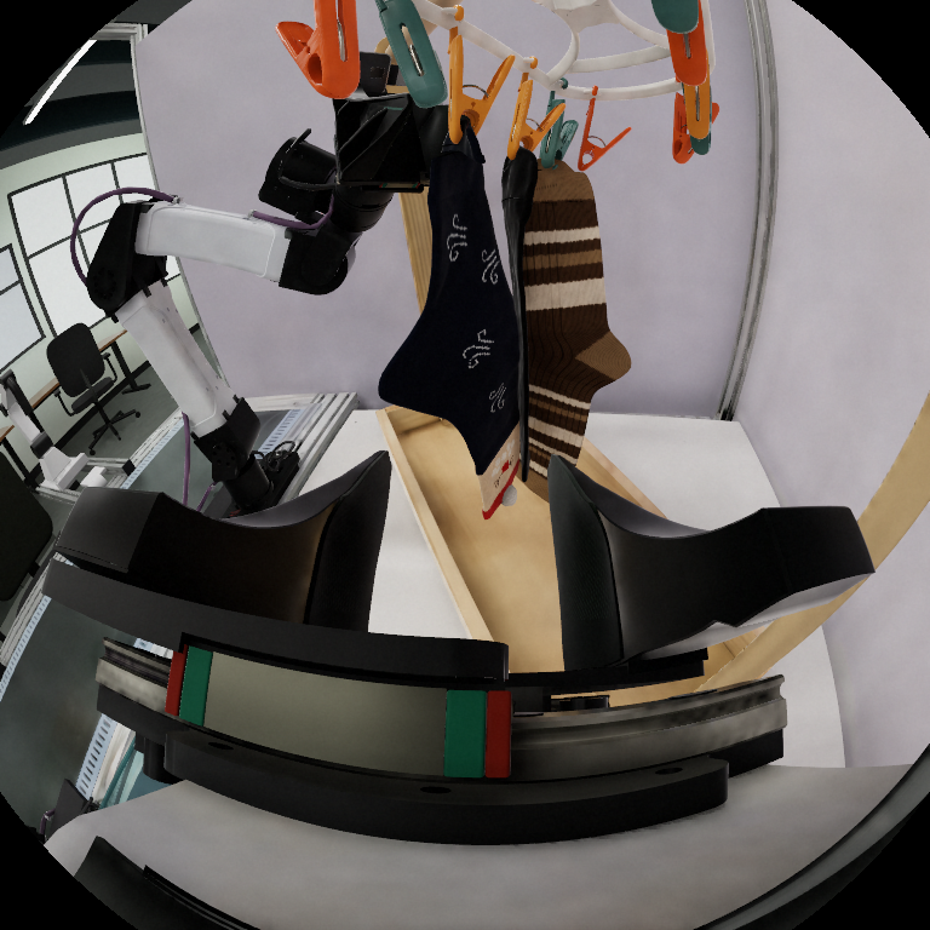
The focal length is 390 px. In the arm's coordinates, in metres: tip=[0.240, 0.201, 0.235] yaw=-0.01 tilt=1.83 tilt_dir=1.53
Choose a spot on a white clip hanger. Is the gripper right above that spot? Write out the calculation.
White clip hanger: pixel (431, 86)
Spot straight below the gripper: (498, 663)
Gap right in the picture ≈ 0.001 m
Gap up in the picture ≈ 0.038 m
Picture right, in the arm's axes = (cos(yaw), sin(yaw)) = (cos(-0.01), sin(-0.01)) = (1.000, -0.010)
Picture up, in the arm's axes = (-sin(yaw), cos(yaw)) = (0.010, 1.000)
Move = gap right · picture right + gap up · picture up = 0.001 · (1.000, -0.010) + 0.038 · (0.010, 1.000) = (0.001, 0.038) m
Target = tip + move = (0.240, 0.201) + (0.001, 0.038) = (0.241, 0.239) m
Length of the move = √(0.001² + 0.038²) = 0.038 m
Lined up (within 0.02 m)? 0.038 ≥ 0.02, so no
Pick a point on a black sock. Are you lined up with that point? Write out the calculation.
Black sock: pixel (516, 184)
Spot straight below the gripper: (498, 663)
Gap right in the picture ≈ 0.035 m
Gap up in the picture ≈ 0.140 m
Picture right, in the arm's axes = (cos(yaw), sin(yaw)) = (cos(-0.01), sin(-0.01)) = (1.000, -0.010)
Picture up, in the arm's axes = (-sin(yaw), cos(yaw)) = (0.010, 1.000)
Move = gap right · picture right + gap up · picture up = 0.035 · (1.000, -0.010) + 0.140 · (0.010, 1.000) = (0.036, 0.140) m
Target = tip + move = (0.240, 0.201) + (0.036, 0.140) = (0.276, 0.341) m
Length of the move = √(0.036² + 0.140²) = 0.145 m
Lined up (within 0.02 m)? 0.145 ≥ 0.02, so no
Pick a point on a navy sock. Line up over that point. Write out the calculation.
Navy sock: pixel (466, 316)
Spot straight below the gripper: (498, 663)
Gap right in the picture ≈ -0.002 m
Gap up in the picture ≈ 0.087 m
Picture right, in the arm's axes = (cos(yaw), sin(yaw)) = (cos(-0.01), sin(-0.01)) = (1.000, -0.010)
Picture up, in the arm's axes = (-sin(yaw), cos(yaw)) = (0.010, 1.000)
Move = gap right · picture right + gap up · picture up = -0.002 · (1.000, -0.010) + 0.087 · (0.010, 1.000) = (-0.001, 0.087) m
Target = tip + move = (0.240, 0.201) + (-0.001, 0.087) = (0.239, 0.288) m
Length of the move = √((-0.001)² + 0.087²) = 0.087 m
Lined up to begin with (within 0.02 m)? 0.087 ≥ 0.02, so no
